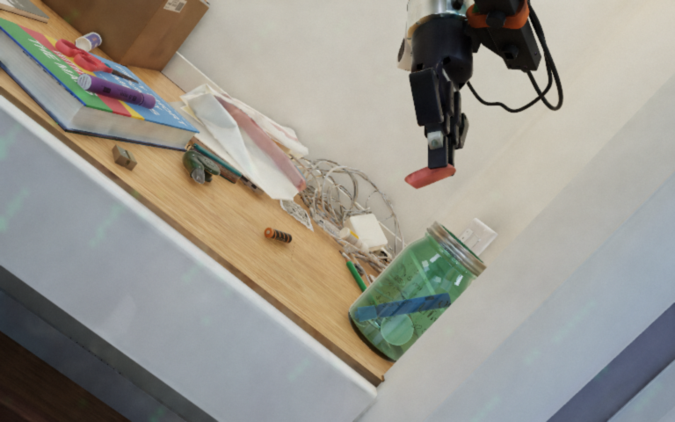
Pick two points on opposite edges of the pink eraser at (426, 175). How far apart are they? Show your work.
Physical span: about 5.4 cm
Opposite edges: (407, 183), (452, 165)
Span in the image = sqrt((452 - 407)^2 + (183 - 165)^2) = 48 px
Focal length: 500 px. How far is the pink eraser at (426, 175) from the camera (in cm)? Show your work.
Depth = focal length * physical span / span in the image = 500 * 5.4 / 48 = 56.2 cm
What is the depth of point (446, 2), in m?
0.58
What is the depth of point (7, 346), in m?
1.16
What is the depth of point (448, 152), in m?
0.57
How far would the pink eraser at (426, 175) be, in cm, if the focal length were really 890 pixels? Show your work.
Depth = focal length * physical span / span in the image = 890 * 5.4 / 48 = 100.1 cm
